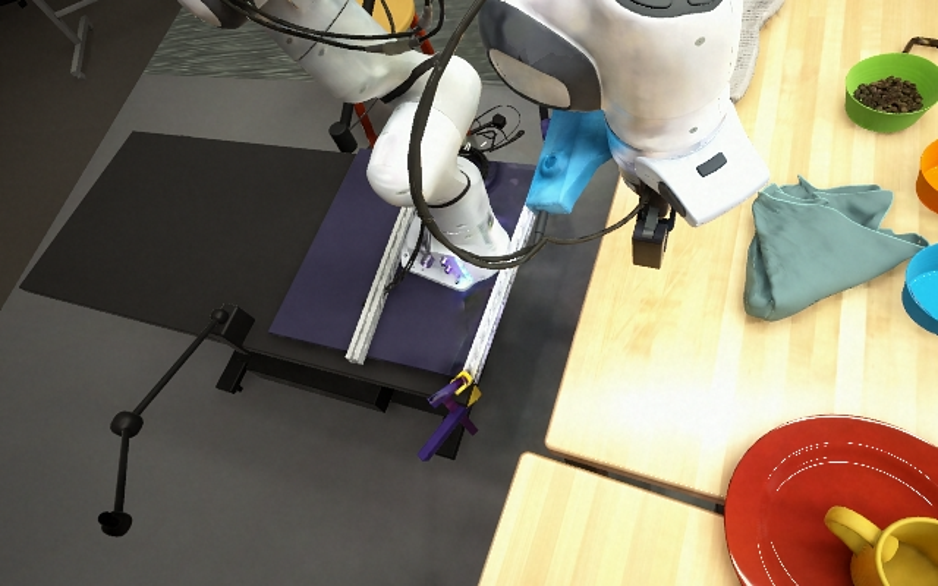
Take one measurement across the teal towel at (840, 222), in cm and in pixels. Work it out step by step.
Physical size ≈ 20.8 cm
Opposite edges: (746, 265), (893, 199)
Size in the image = √((893 - 746)² + (265 - 199)²) = 161 px
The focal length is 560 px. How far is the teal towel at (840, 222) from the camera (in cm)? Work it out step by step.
Depth = focal length × physical size / size in the image = 560 × 20.8 / 161 = 72.3 cm
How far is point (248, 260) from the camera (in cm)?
127.4
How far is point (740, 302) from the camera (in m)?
0.737
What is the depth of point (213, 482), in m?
1.839
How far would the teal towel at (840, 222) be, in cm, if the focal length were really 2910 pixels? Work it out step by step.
Depth = focal length × physical size / size in the image = 2910 × 20.8 / 161 = 376.0 cm
